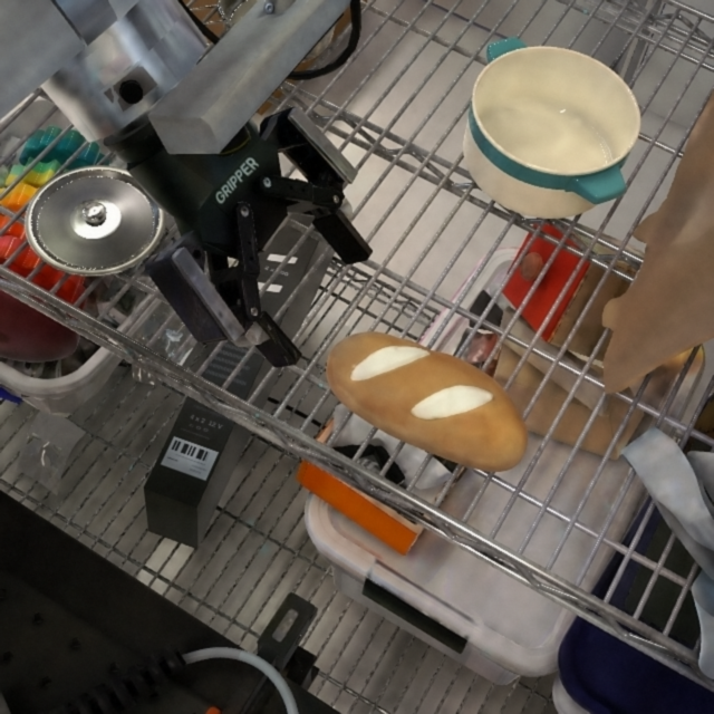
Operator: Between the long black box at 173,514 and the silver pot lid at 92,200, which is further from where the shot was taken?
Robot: the long black box
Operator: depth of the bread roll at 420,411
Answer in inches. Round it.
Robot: 29 inches
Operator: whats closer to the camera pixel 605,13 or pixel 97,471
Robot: pixel 97,471
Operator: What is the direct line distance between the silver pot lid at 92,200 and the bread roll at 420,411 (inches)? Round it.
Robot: 12 inches
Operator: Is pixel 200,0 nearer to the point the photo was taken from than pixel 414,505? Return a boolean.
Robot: false
